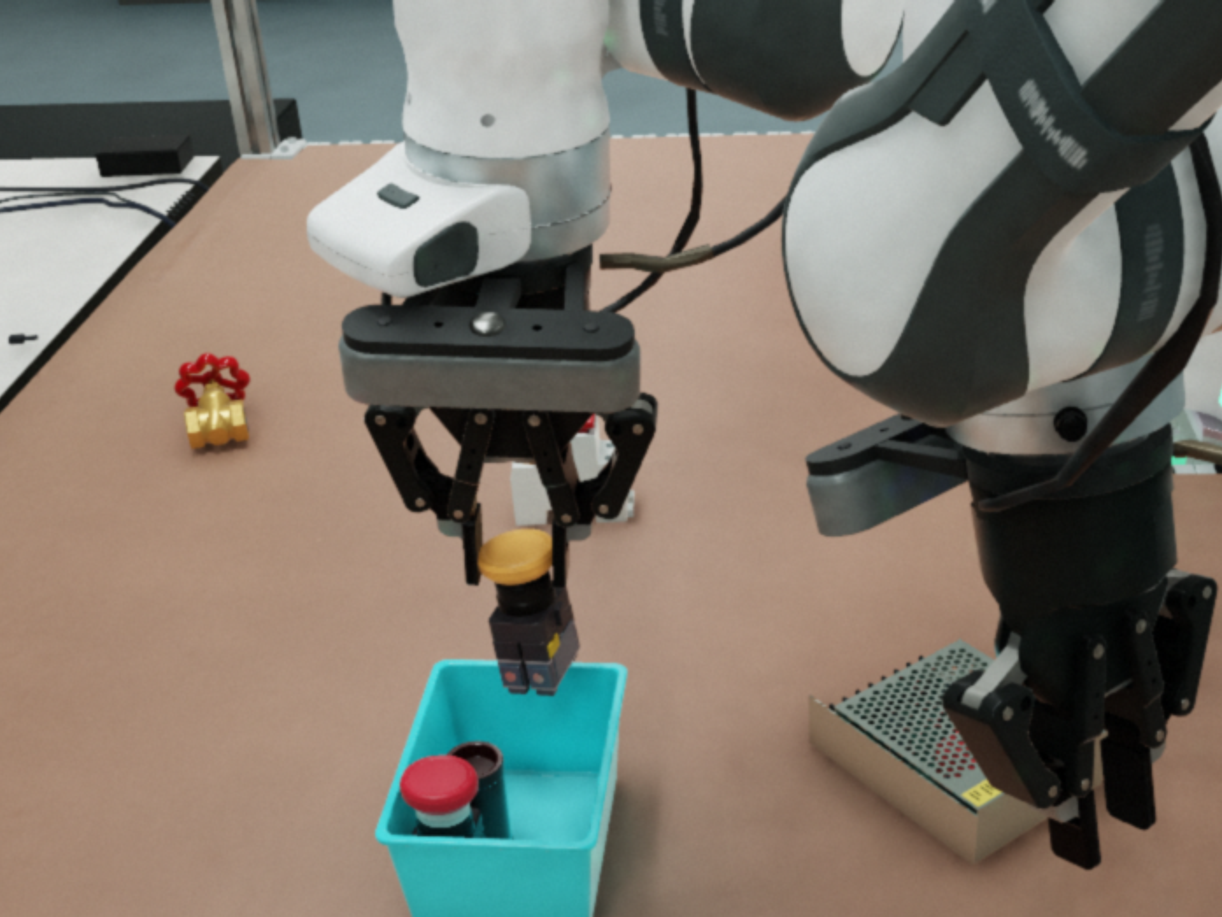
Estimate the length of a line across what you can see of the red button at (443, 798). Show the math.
True span ≈ 3.3 cm
Opposite edges: (407, 803), (474, 794)
Span in the image = sqrt((474 - 407)^2 + (803 - 794)^2) = 68 px
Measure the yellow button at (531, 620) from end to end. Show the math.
True span ≈ 8.6 cm
Opposite edges: (512, 531), (547, 695)
Span in the image = sqrt((547 - 512)^2 + (695 - 531)^2) = 168 px
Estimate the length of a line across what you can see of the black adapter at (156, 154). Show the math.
True span ≈ 11.4 cm
Opposite edges: (96, 157), (194, 153)
Span in the image = sqrt((194 - 96)^2 + (157 - 153)^2) = 98 px
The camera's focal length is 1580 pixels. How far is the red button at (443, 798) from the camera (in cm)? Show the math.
Depth = focal length * true span / span in the image = 1580 * 3.3 / 68 = 76.7 cm
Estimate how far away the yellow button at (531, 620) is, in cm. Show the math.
Depth = focal length * true span / span in the image = 1580 * 8.6 / 168 = 80.9 cm
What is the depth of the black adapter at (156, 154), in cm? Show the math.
Depth = focal length * true span / span in the image = 1580 * 11.4 / 98 = 183.8 cm
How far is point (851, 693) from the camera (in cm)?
96.1
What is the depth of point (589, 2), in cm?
62.4
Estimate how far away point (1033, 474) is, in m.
0.571
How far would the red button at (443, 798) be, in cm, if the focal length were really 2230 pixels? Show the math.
Depth = focal length * true span / span in the image = 2230 * 3.3 / 68 = 108.2 cm
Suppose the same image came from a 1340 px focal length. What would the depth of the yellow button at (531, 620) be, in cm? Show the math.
Depth = focal length * true span / span in the image = 1340 * 8.6 / 168 = 68.6 cm
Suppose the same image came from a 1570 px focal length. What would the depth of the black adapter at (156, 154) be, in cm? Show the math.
Depth = focal length * true span / span in the image = 1570 * 11.4 / 98 = 182.6 cm
